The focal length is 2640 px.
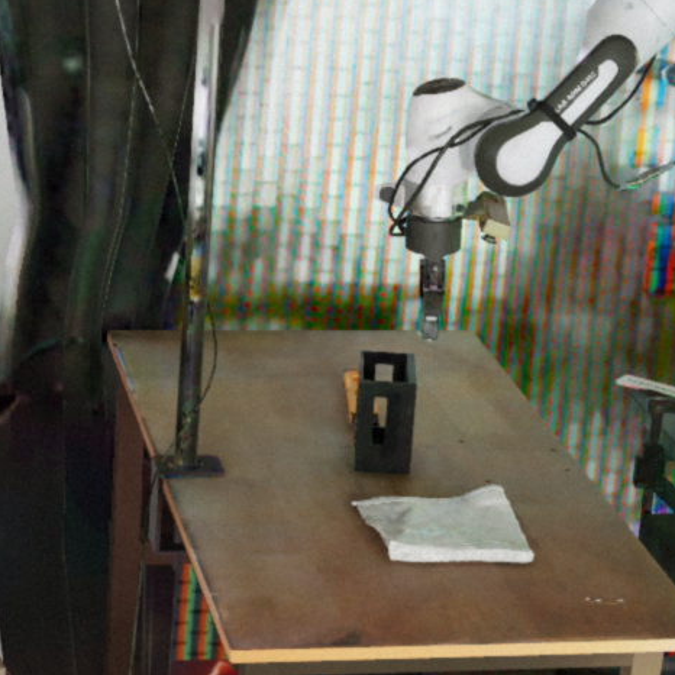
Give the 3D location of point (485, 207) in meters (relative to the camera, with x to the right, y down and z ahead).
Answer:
(0.201, -0.175, 3.583)

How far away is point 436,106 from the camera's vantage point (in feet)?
11.480

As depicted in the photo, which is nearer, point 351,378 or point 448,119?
point 448,119

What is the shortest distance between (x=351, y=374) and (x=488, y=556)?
680 millimetres

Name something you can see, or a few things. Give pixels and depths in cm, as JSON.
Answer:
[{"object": "white folded cloth", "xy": [446, 522], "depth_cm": 346.5}, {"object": "black box", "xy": [384, 454], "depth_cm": 364.5}]

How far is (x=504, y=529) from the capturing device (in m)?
3.457

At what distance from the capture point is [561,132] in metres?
3.455

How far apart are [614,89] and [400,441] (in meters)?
0.571

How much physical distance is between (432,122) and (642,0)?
317 millimetres

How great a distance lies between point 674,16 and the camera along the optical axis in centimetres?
348.1

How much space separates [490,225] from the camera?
353.4 centimetres

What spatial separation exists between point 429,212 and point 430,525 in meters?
0.423

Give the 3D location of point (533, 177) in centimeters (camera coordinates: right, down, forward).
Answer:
(25.6, -20.9, 345.7)

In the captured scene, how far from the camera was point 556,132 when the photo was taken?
345.3cm

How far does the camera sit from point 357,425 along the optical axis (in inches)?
143.03

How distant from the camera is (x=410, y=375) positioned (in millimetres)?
3645
